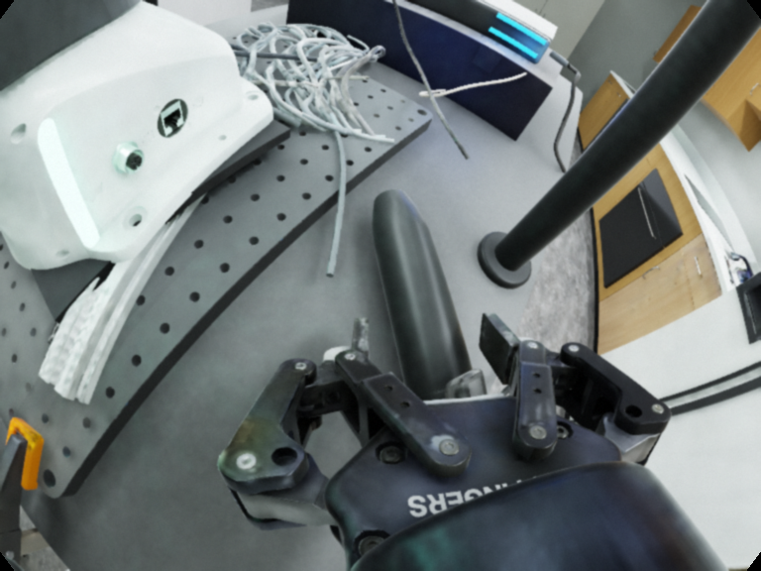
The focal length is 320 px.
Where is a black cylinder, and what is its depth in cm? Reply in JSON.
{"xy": [433, 331], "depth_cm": 16.5}
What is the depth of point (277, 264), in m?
0.202
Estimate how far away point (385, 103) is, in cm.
29.2
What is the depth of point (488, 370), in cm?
20.6
